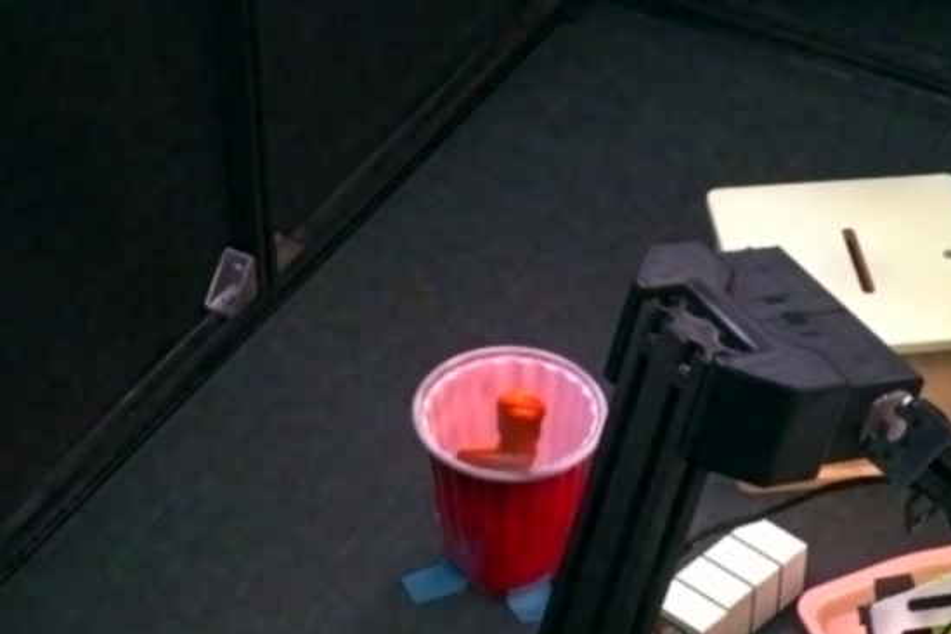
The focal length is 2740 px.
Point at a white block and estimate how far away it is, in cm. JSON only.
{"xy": [738, 565], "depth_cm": 146.6}
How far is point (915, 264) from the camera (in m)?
1.55
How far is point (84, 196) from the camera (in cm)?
148.3
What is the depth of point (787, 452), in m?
0.94
